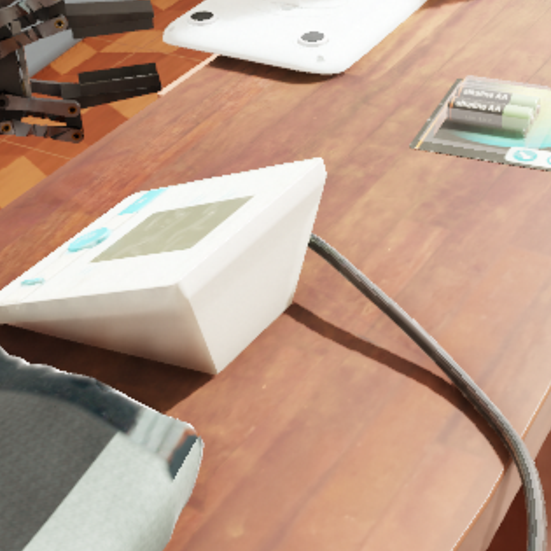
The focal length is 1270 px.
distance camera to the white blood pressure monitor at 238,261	54 cm
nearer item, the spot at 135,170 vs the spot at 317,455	the spot at 317,455
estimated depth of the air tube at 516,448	51 cm
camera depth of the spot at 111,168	72 cm
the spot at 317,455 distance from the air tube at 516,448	8 cm
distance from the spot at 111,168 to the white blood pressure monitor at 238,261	21 cm
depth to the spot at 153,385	56 cm
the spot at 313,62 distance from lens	79 cm
